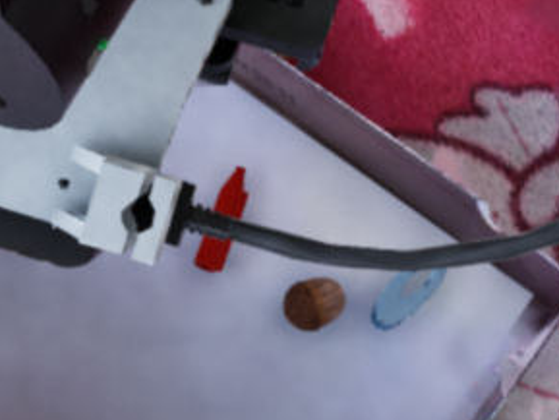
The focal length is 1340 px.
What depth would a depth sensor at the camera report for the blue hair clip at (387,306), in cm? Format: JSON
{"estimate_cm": 47.6}
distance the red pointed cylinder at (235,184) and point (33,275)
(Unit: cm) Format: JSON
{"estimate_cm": 8.0}
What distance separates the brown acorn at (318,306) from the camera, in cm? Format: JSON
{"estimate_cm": 46.9}
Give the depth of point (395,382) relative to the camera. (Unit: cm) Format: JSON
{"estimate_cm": 48.1}
